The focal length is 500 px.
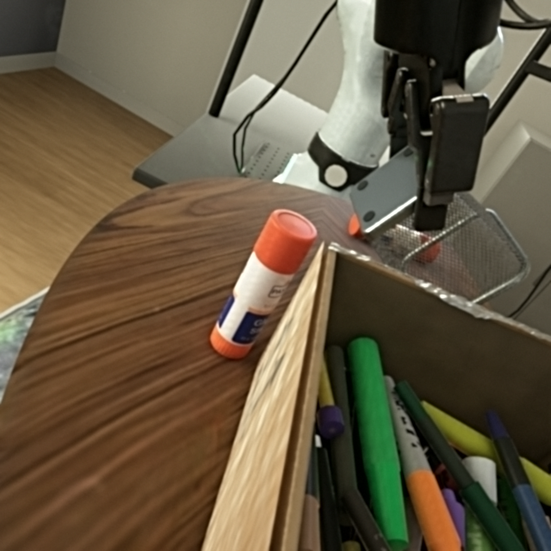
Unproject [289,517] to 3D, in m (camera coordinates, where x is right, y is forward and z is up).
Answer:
(0.004, 0.133, -0.064)

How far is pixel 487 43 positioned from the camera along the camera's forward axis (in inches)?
11.70

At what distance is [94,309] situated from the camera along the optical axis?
0.980ft

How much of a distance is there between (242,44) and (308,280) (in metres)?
0.993

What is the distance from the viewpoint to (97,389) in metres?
0.258

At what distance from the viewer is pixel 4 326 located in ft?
2.981

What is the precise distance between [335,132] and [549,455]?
576mm

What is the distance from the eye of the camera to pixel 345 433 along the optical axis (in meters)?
0.233

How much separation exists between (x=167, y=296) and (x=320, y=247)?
0.124 meters

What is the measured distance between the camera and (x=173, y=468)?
243 millimetres

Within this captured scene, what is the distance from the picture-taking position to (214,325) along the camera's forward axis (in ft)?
1.091

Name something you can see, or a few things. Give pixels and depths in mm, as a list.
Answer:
- glue stick [244,321]: 297 mm
- pen [367,533]: 192 mm
- highlighter [387,483]: 213 mm

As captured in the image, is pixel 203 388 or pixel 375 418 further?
pixel 203 388

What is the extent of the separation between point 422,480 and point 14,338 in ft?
2.777

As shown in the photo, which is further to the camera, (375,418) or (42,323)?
(42,323)

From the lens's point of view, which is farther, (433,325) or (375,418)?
(433,325)

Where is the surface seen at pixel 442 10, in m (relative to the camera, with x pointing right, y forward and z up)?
(0.092, 0.277, 0.146)

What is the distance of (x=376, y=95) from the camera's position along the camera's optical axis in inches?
29.37
